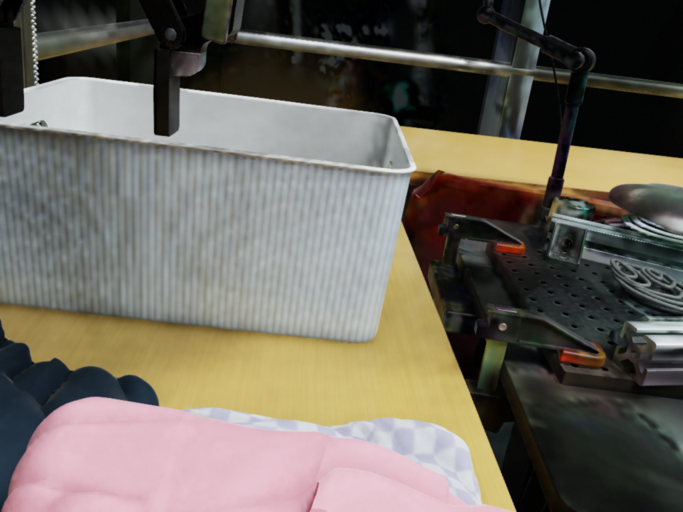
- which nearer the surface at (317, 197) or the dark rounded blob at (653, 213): the surface at (317, 197)
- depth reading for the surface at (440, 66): 1681 mm
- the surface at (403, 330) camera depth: 615 mm
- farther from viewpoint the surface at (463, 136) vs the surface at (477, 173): the surface at (463, 136)
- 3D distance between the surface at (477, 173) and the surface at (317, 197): 805 mm
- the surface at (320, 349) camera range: 563 mm
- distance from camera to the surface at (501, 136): 1751 mm
